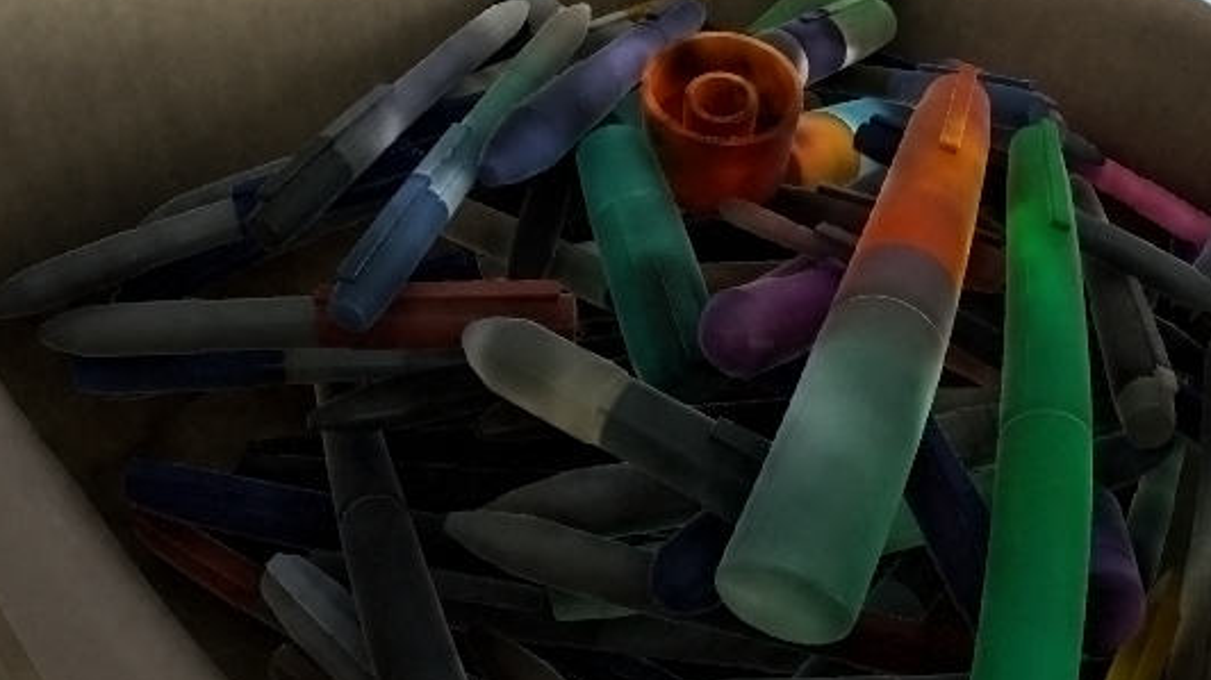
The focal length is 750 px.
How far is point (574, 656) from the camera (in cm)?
11.3
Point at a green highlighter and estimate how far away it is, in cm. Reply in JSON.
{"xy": [1027, 556], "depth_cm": 6.4}
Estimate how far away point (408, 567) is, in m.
0.083
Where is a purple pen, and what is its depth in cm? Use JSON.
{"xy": [595, 80], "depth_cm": 12.1}
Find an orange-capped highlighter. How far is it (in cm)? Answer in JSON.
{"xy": [875, 342], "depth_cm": 7.4}
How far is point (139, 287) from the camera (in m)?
0.118
